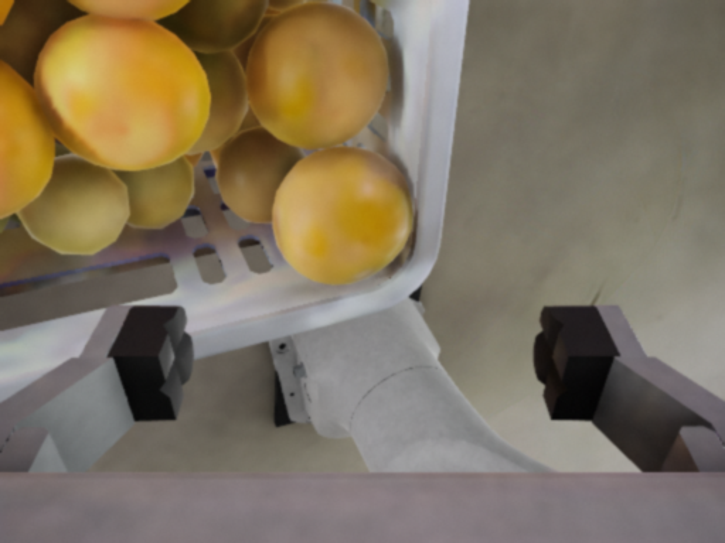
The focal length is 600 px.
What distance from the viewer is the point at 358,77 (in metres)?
0.238

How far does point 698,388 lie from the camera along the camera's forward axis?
0.101 m

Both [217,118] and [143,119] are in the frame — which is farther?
[217,118]

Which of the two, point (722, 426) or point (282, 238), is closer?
point (722, 426)

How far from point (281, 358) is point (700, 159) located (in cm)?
59.7

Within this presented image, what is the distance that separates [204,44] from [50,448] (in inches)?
7.76

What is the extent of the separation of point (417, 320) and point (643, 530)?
570 mm

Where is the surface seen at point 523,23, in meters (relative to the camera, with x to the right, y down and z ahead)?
(0.151, -0.234, 0.561)

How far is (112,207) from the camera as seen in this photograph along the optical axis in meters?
0.263

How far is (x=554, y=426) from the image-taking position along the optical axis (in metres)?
1.027

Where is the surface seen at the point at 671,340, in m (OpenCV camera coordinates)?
(0.531, 0.118, 1.023)

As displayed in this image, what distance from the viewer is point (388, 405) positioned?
0.520 meters

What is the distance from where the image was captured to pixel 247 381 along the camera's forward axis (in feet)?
2.216

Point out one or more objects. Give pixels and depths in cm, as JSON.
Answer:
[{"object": "round fruit", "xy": [366, 225], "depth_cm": 25.5}]

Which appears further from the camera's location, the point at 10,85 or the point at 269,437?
the point at 269,437

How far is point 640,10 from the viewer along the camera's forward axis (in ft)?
1.992

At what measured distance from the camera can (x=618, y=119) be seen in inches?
26.76

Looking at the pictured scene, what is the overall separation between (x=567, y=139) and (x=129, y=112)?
0.560 metres
